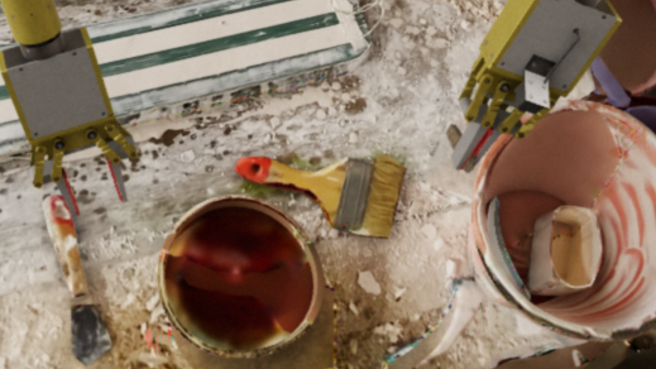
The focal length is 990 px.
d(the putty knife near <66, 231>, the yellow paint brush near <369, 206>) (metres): 0.37
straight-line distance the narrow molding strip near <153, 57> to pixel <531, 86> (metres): 0.51
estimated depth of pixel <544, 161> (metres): 1.23
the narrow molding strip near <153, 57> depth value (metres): 1.22
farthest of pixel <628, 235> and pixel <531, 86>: pixel <628, 235>
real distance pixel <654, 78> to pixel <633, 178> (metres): 0.68
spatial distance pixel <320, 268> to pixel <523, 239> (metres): 0.27
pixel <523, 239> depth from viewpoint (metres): 1.25
